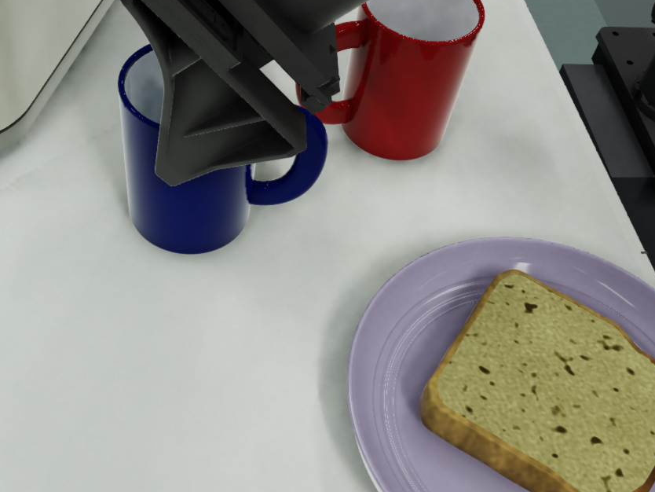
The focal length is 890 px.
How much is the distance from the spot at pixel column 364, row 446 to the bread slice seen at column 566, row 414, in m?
approx. 0.100 m
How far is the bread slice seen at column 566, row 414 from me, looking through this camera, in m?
approx. 0.423 m
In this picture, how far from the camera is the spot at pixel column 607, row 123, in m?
approx. 0.769 m
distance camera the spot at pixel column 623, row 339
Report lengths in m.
approx. 0.455 m
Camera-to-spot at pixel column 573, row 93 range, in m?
approx. 0.792 m
